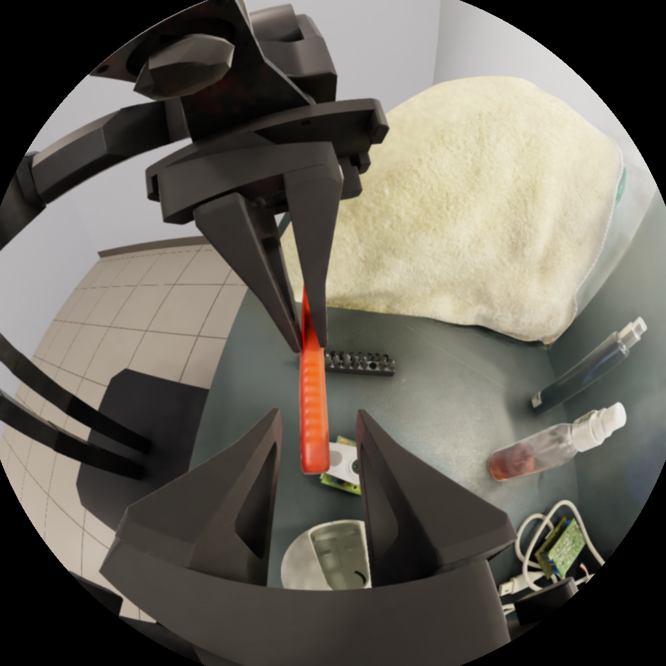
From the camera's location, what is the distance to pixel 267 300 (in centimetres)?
9.8

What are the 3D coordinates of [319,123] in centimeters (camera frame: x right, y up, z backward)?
(-0.5, 7.9, -6.9)

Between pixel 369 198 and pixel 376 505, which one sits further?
pixel 369 198

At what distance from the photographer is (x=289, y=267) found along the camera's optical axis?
0.870ft

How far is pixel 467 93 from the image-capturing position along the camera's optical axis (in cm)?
10.7

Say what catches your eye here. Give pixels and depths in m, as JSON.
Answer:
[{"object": "beige usb cable", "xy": [527, 521], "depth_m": 0.126}, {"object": "dark tall spray bottle", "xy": [596, 363], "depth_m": 0.119}, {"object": "black screwdriver bit strip", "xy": [381, 365], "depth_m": 0.221}, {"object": "clear spray bottle", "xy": [519, 458], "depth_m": 0.130}, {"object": "red tester screwdriver", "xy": [318, 446], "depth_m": 0.092}]

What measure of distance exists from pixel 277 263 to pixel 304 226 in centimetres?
4.8

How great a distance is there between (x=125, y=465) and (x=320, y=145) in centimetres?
83.6

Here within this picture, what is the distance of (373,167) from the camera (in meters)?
0.17

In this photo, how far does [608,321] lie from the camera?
0.14 m

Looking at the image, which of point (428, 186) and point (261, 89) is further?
point (428, 186)

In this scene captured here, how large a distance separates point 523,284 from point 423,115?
0.625ft

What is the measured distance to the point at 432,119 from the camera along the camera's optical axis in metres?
0.13

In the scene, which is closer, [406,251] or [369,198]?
[369,198]

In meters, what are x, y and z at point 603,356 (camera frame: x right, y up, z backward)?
(0.223, -0.020, -0.112)

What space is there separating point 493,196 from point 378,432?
22.6cm

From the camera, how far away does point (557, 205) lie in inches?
5.76

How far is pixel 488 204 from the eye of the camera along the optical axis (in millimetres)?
175
